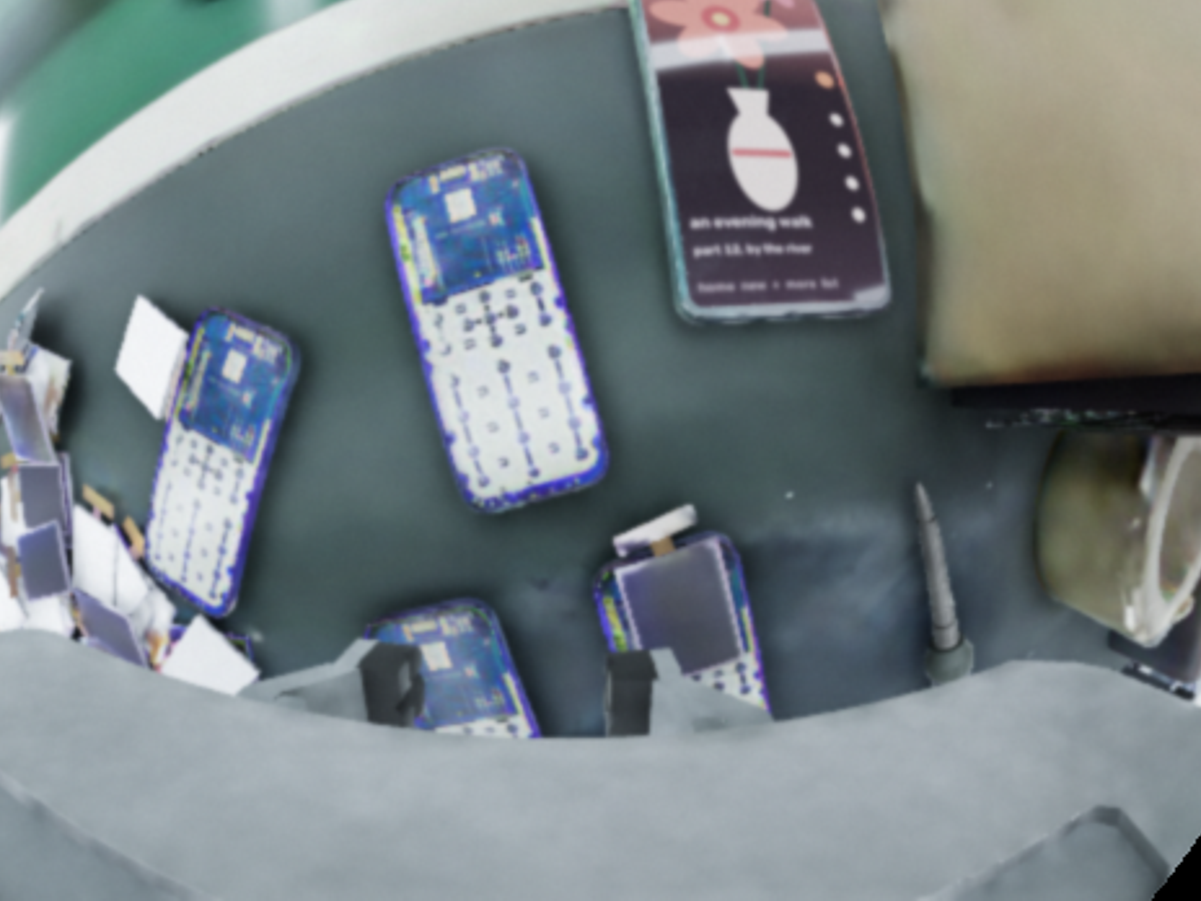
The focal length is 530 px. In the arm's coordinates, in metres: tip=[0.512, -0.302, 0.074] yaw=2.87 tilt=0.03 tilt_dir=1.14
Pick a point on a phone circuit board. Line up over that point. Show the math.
Phone circuit board: pixel (449, 252)
Going straight down, the gripper lands at: (531, 588)
Offset right in the picture ≈ -0.025 m
Offset up in the picture ≈ 0.110 m
Picture right, in the arm's axes = (cos(yaw), sin(yaw)) = (cos(2.87), sin(2.87)) = (-0.963, 0.268)
Picture up, in the arm's axes = (-sin(yaw), cos(yaw)) = (-0.268, -0.963)
Move = offset right × picture right + offset up × picture up = -0.025 × (-0.963, 0.268) + 0.110 × (-0.268, -0.963) = (-0.005, -0.113) m
Goal = tip + move = (0.512, -0.302) + (-0.005, -0.113) = (0.507, -0.415) m
Length of the move = √((-0.005)² + (-0.113)²) = 0.113 m
Lined up to begin with (within 0.02 m)? 0.113 ≥ 0.02, so no
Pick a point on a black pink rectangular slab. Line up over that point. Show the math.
Black pink rectangular slab: pixel (707, 47)
Going straight down, the gripper lands at: (531, 588)
Offset right in the picture ≈ 0.063 m
Offset up in the picture ≈ 0.192 m
Picture right, in the arm's axes = (cos(yaw), sin(yaw)) = (cos(2.87), sin(2.87)) = (-0.963, 0.268)
Picture up, in the arm's axes = (-sin(yaw), cos(yaw)) = (-0.268, -0.963)
Move = offset right × picture right + offset up × picture up = 0.063 × (-0.963, 0.268) + 0.192 × (-0.268, -0.963) = (-0.112, -0.168) m
Goal = tip + move = (0.512, -0.302) + (-0.112, -0.168) = (0.400, -0.470) m
Length of the move = √((-0.112)² + (-0.168)²) = 0.202 m
Lined up to begin with (within 0.02 m)? 0.202 ≥ 0.02, so no
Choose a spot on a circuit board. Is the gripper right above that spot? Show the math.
Circuit board: pixel (231, 405)
Going straight down, the gripper lands at: (531, 588)
Offset right in the picture ≈ -0.107 m
Offset up in the picture ≈ 0.061 m
Picture right, in the arm's axes = (cos(yaw), sin(yaw)) = (cos(2.87), sin(2.87)) = (-0.963, 0.268)
Picture up, in the arm's axes = (-sin(yaw), cos(yaw)) = (-0.268, -0.963)
Move = offset right × picture right + offset up × picture up = -0.107 × (-0.963, 0.268) + 0.061 × (-0.268, -0.963) = (0.087, -0.087) m
Goal = tip + move = (0.512, -0.302) + (0.087, -0.087) = (0.599, -0.389) m
Length of the move = √(0.087² + (-0.087)²) = 0.123 m
Lined up (within 0.02 m)? 0.123 ≥ 0.02, so no
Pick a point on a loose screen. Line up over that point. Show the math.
Loose screen: pixel (50, 552)
Going straight down, the gripper lands at: (531, 588)
Offset right in the picture ≈ -0.227 m
Offset up in the picture ≈ -0.007 m (measured parallel to the ground, though from here the point appears above the landing spot)
Picture right, in the arm's axes = (cos(yaw), sin(yaw)) = (cos(2.87), sin(2.87)) = (-0.963, 0.268)
Picture up, in the arm's axes = (-sin(yaw), cos(yaw)) = (-0.268, -0.963)
Move = offset right × picture right + offset up × picture up = -0.227 × (-0.963, 0.268) + (-0.007) × (-0.268, -0.963) = (0.220, -0.054) m
Goal = tip + move = (0.512, -0.302) + (0.220, -0.054) = (0.732, -0.356) m
Length of the move = √(0.220² + (-0.054)²) = 0.227 m
Lined up to begin with (within 0.02 m)? 0.227 ≥ 0.02, so no
